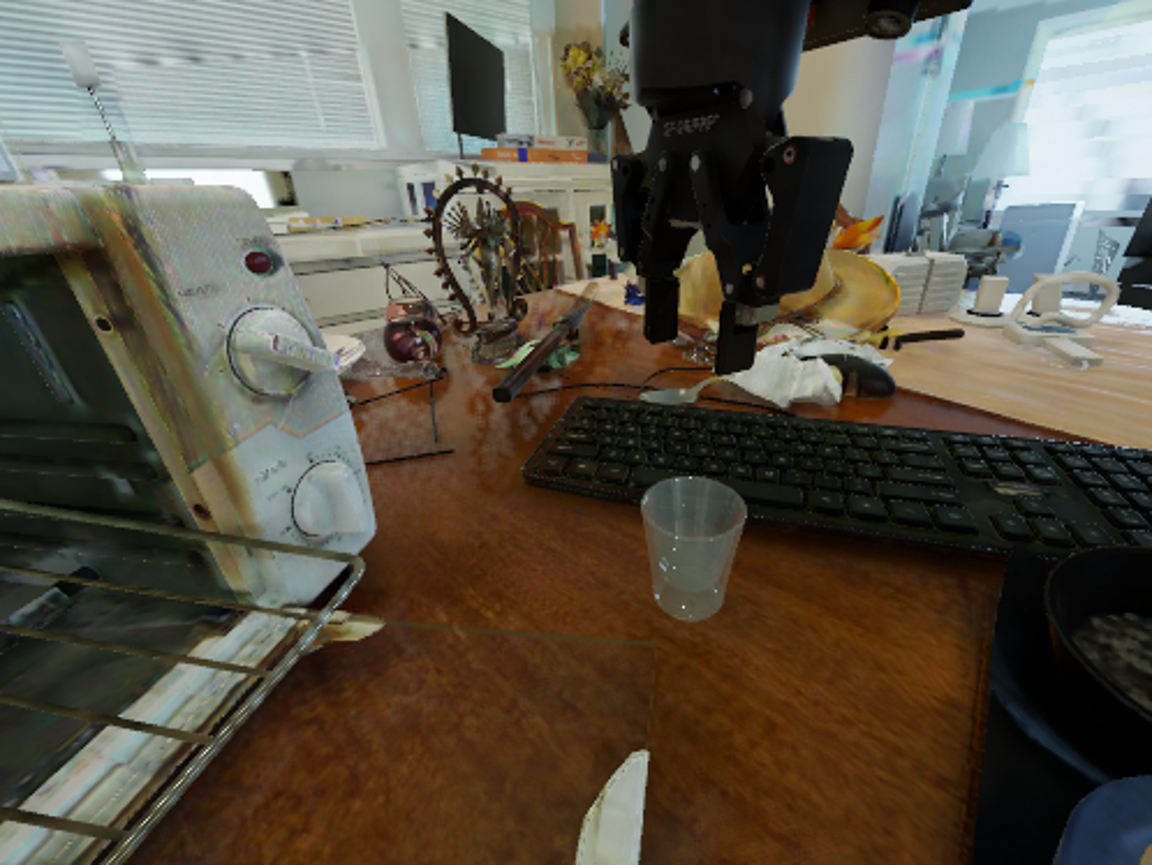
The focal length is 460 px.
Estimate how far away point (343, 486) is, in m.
0.217
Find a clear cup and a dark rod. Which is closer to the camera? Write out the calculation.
Clear cup: pixel (678, 509), depth ≈ 24.9 cm
Dark rod: pixel (526, 366), depth ≈ 42.9 cm
Compare the depths: 24.9 < 42.9
Closer: clear cup
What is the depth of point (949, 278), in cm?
72.6
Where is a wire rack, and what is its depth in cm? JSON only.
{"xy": [114, 861], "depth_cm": 10.0}
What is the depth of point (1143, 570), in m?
0.194
